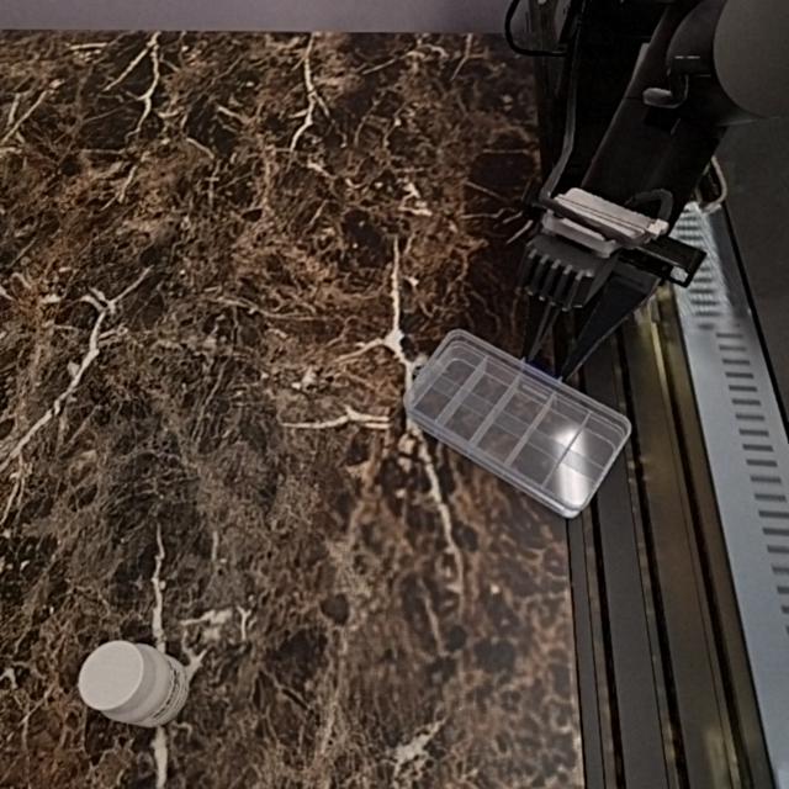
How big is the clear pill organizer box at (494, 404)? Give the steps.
Actual size ≈ 12.7 cm
Opposite edges: (426, 362), (606, 473)
Size in the image = sqrt((606 - 426)^2 + (473 - 362)^2) = 211 px
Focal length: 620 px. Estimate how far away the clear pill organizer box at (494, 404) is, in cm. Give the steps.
Distance = focal length * actual size / size in the image = 620 * 12.7 / 211 = 37.3 cm
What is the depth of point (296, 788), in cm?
29.9
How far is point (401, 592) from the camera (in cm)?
34.7
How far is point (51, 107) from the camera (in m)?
0.609
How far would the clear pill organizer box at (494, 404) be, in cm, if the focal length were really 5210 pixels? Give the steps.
Distance = focal length * actual size / size in the image = 5210 * 12.7 / 211 = 313.6 cm
